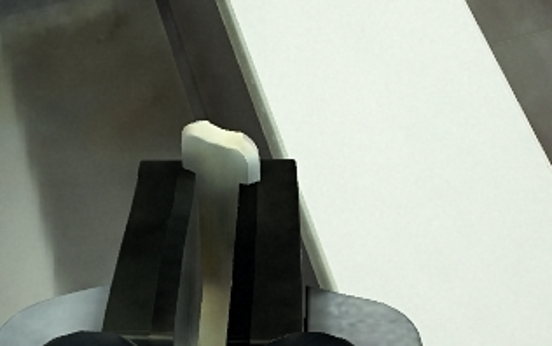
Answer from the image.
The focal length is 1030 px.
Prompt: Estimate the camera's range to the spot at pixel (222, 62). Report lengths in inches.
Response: 17.7

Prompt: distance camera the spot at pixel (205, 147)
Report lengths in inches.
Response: 4.9

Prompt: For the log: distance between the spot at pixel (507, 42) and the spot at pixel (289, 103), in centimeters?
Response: 113.8

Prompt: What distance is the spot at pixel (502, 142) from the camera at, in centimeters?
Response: 35.4

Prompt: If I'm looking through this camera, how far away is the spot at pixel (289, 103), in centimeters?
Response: 36.2

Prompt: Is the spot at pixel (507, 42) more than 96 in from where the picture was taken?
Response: No.

